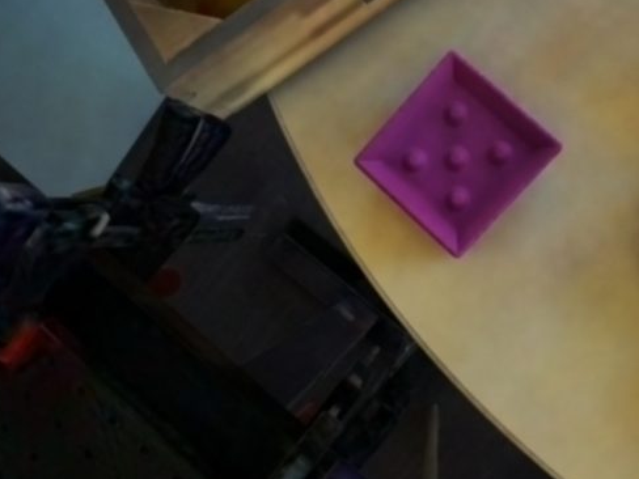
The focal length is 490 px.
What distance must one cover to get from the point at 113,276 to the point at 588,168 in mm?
274

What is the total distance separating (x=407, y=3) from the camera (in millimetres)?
228

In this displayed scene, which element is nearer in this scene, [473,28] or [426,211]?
[426,211]

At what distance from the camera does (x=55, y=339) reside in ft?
1.02

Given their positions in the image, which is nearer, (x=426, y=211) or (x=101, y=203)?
(x=426, y=211)

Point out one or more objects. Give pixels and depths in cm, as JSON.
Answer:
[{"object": "magenta block", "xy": [483, 160], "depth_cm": 17.2}]

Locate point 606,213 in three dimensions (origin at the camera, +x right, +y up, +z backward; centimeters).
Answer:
(12.9, 1.1, -20.5)

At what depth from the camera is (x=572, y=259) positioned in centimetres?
20.9

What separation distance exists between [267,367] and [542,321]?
19.93 inches

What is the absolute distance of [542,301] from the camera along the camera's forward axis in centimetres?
21.4

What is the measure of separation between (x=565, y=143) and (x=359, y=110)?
3.83 inches

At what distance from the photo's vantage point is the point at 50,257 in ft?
0.96

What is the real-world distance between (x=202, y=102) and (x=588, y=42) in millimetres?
176

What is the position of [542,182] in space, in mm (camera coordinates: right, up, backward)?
(102, 26, -212)

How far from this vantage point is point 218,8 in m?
0.22

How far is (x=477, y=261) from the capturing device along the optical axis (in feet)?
0.73

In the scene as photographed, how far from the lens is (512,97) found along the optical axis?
21.5 cm

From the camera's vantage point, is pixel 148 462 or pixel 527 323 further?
pixel 148 462
